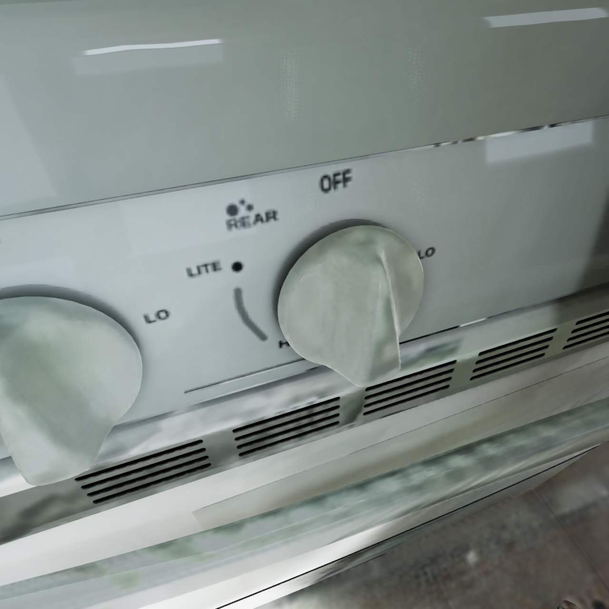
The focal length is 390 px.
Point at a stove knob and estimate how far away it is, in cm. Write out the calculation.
Pixel: (347, 310)
Edge pixels: (329, 367), (371, 225)
Apparent span = √((371 - 329)² + (367 - 225)²) = 148 px
Real span ≈ 4.7 cm
Distance from the camera = focal length × real span / apparent span = 390 × 4.7 / 148 = 12.4 cm
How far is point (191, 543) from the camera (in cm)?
12.8
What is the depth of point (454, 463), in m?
0.149
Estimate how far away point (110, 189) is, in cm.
9.2
